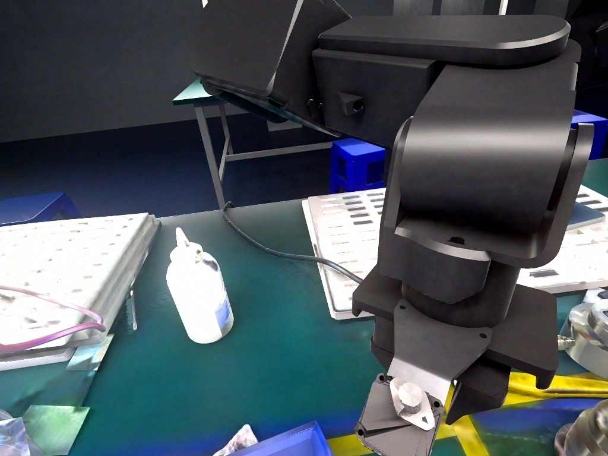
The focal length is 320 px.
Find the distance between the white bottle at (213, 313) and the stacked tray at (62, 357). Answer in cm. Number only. 15.0
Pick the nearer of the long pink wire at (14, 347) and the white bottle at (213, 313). long pink wire
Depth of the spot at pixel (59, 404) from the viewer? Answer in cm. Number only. 27.2
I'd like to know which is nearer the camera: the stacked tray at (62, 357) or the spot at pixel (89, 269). stacked tray at (62, 357)
